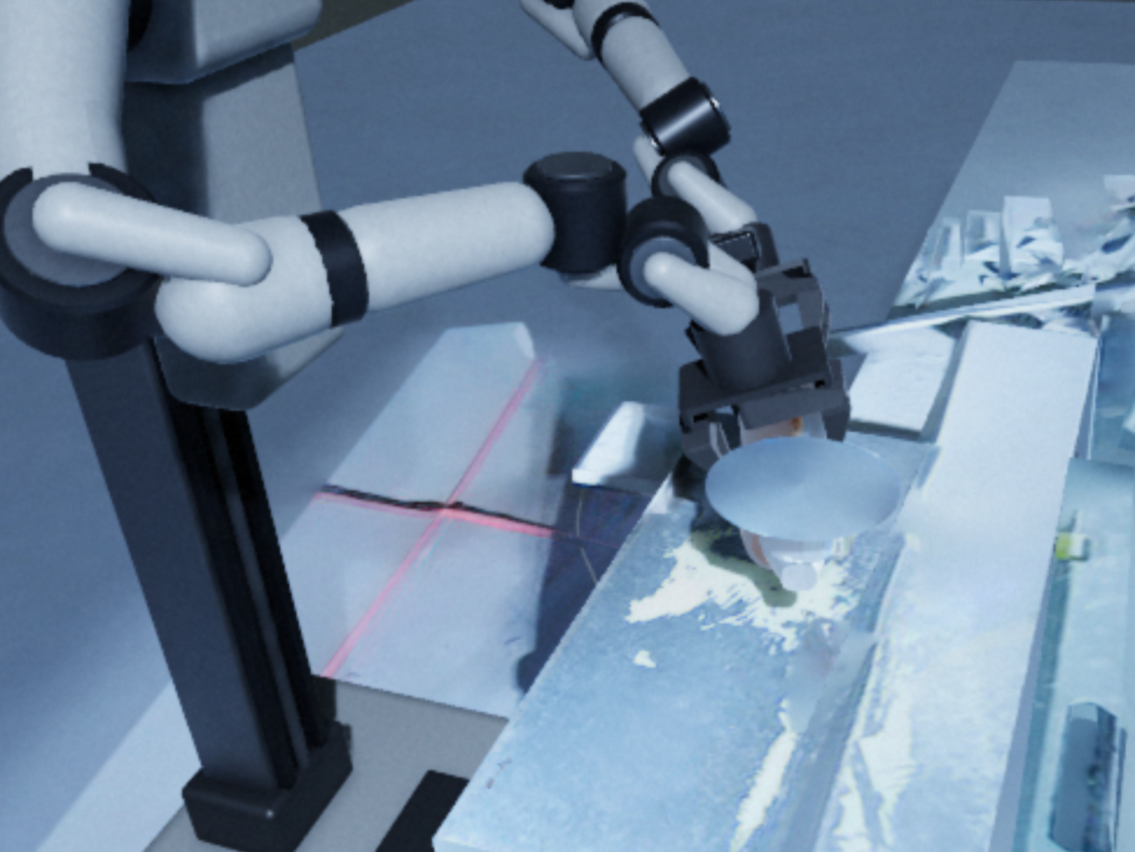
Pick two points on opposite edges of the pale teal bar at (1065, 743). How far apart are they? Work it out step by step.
Physical size: about 6.3 cm
Endpoints: (1027, 740), (1127, 749)
Apparent size = sqrt((1127 - 1027)^2 + (749 - 740)^2) = 100 px
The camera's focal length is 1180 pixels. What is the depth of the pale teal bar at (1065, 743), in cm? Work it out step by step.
Depth = focal length * physical size / apparent size = 1180 * 6.3 / 100 = 74.3 cm
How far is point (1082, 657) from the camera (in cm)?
75.7
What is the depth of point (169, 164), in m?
0.88
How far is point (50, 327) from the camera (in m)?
0.59
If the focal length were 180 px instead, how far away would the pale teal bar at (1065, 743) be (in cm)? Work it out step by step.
Depth = focal length * physical size / apparent size = 180 * 6.3 / 100 = 11.3 cm
